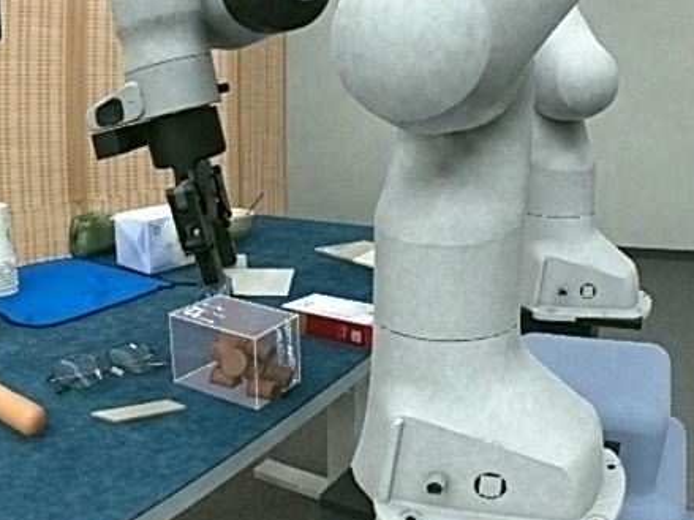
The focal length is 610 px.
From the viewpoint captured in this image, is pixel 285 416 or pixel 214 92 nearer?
pixel 214 92

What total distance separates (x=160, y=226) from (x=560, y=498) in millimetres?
850

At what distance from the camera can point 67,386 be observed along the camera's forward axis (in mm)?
606

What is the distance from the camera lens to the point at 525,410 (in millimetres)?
405

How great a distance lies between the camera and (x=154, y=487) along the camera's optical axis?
46.1cm

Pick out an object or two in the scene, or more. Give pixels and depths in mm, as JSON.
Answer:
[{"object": "blue cloth", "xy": [52, 294], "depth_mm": 912}, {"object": "light tan wooden rod", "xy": [22, 419], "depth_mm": 498}, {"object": "eyeglasses", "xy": [144, 359], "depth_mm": 682}]

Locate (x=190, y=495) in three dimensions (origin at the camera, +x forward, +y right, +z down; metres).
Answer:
(0.482, -0.128, 0.202)

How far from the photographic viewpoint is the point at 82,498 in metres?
0.43

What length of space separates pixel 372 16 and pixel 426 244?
0.15 meters

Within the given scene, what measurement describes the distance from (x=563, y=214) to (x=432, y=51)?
59.7 cm

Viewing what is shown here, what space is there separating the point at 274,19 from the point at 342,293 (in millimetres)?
566

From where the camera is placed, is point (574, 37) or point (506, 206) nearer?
point (506, 206)

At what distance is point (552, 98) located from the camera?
75.9cm

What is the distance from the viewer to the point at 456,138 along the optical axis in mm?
435

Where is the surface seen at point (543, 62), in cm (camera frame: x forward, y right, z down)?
(75.6, 26.4, -25.6)

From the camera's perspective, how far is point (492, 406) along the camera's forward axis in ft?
1.33

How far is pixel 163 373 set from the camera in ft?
2.21

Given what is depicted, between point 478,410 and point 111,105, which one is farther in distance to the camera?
point 111,105
